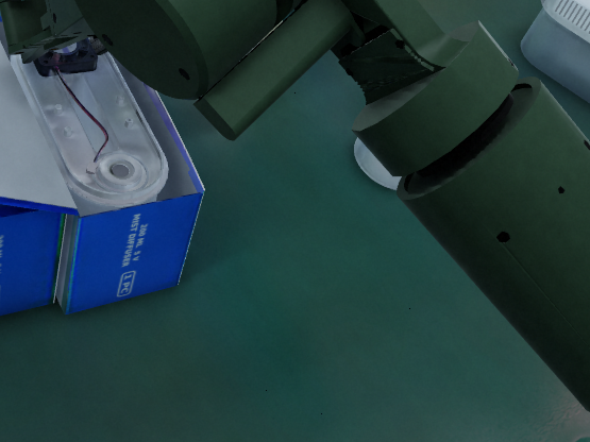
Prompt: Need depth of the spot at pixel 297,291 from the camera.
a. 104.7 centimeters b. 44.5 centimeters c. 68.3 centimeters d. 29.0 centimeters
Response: c.

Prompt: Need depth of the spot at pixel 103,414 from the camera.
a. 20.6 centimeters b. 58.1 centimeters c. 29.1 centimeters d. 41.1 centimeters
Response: b.

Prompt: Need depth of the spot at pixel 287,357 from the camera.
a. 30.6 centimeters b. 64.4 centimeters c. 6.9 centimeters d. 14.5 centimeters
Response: b.

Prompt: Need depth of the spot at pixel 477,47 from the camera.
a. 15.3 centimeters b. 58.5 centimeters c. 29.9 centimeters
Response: c.

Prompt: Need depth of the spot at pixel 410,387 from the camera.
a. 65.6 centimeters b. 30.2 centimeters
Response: a.

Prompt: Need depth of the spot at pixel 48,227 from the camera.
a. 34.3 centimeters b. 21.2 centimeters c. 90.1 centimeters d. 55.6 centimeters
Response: d.

